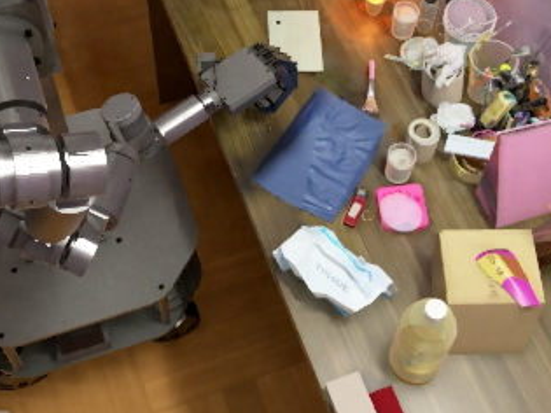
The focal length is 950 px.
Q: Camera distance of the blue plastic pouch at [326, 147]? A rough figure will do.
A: 176 cm
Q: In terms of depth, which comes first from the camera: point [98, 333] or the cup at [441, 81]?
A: the cup at [441, 81]
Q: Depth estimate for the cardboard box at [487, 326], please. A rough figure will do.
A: 153 cm
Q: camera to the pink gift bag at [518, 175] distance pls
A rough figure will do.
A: 161 cm
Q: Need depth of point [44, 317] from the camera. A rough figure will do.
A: 195 cm
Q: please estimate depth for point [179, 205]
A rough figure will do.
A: 208 cm
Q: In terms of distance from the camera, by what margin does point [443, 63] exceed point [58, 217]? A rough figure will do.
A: 50 cm
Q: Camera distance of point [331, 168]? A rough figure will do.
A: 174 cm
